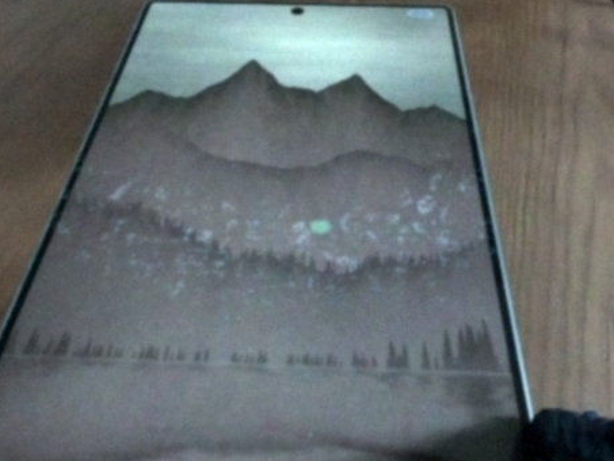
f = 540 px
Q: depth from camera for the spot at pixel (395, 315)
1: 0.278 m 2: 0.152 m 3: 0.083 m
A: 3
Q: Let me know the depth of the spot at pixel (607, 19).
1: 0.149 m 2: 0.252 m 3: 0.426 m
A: 3
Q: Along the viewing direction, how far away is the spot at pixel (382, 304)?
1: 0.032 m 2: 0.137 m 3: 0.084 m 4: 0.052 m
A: 3
